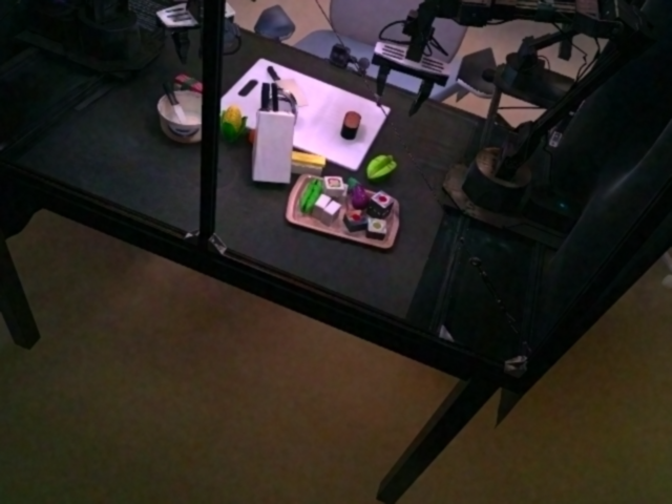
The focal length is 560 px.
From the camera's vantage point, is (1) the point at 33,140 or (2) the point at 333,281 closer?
(2) the point at 333,281

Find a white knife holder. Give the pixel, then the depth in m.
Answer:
[274,144], 1.104 m

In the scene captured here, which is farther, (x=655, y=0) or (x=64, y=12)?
(x=64, y=12)

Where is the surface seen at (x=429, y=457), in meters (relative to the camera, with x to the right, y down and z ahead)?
(0.213, 0.466, 1.270)

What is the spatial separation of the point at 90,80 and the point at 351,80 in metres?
0.631

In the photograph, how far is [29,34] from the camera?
1279mm

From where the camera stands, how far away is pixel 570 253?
975 mm

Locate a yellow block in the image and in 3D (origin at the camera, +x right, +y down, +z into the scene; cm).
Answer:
(301,159), at (-7.2, -19.5, 117.4)

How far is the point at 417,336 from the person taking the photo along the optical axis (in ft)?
3.170

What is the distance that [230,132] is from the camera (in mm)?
1187

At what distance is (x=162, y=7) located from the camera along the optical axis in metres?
1.515

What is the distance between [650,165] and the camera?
0.794 meters

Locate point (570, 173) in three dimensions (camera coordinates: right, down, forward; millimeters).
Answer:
(538, -179, 1283)

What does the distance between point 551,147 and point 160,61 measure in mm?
995

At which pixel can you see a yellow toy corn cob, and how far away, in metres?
(229, 137), 1.199 metres

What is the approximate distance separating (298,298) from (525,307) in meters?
0.436

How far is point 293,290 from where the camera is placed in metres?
0.991

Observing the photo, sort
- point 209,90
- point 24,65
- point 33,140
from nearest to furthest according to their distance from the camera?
point 209,90 < point 33,140 < point 24,65

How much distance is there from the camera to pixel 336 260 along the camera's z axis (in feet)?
3.467

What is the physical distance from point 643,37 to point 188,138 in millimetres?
847
